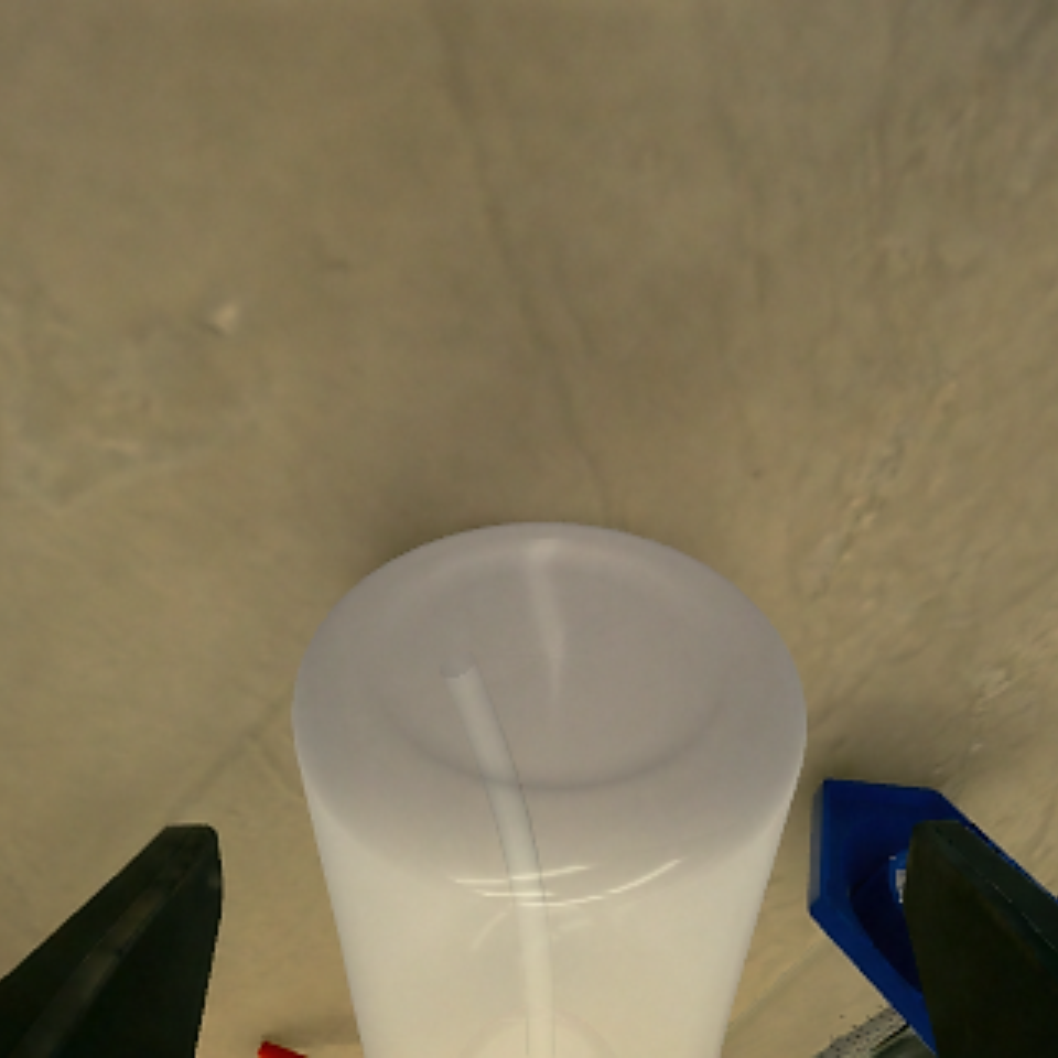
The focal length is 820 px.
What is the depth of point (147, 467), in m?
0.103
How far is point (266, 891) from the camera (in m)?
0.152
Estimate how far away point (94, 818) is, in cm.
13.4
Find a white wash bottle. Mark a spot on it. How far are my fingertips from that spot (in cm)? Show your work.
Where the fingertips would meet: pixel (558, 925), depth ≈ 9.9 cm
White wash bottle: pixel (537, 748), depth ≈ 8.2 cm
Forward = object depth - fingertip depth = 8.2 - 9.9 = -1.7 cm
Right of the fingertips ≈ -0.3 cm
Down from the fingertips ≈ -2.6 cm
Straight-line distance = √(forward² + right² + down²) = √((-1.7)² + (-0.3)² + (-2.6)²) = 3.1 cm
